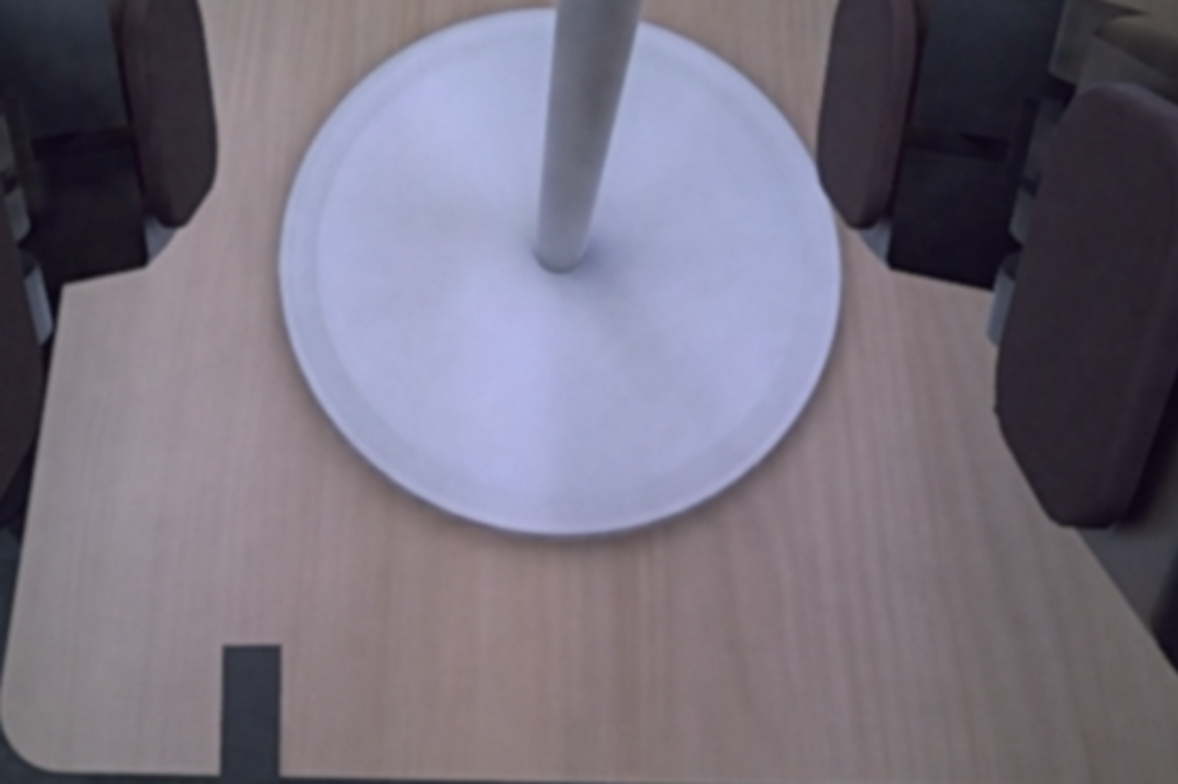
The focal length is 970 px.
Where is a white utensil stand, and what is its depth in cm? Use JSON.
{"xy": [515, 287], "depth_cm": 35.6}
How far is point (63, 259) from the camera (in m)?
0.113
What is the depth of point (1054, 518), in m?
0.070
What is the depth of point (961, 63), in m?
0.105
